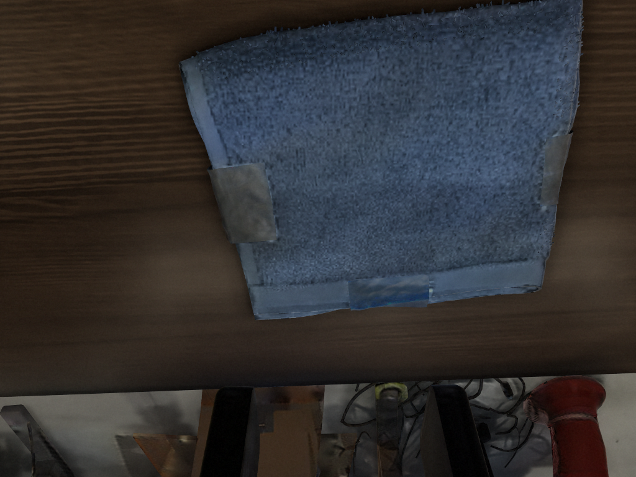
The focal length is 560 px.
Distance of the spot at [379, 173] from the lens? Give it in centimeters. 27
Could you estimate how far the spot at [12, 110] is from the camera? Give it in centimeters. 25
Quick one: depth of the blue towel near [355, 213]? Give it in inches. 11
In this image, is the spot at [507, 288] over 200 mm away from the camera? yes
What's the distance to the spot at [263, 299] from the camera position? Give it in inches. 13
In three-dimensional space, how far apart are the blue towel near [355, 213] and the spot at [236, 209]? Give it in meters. 0.06
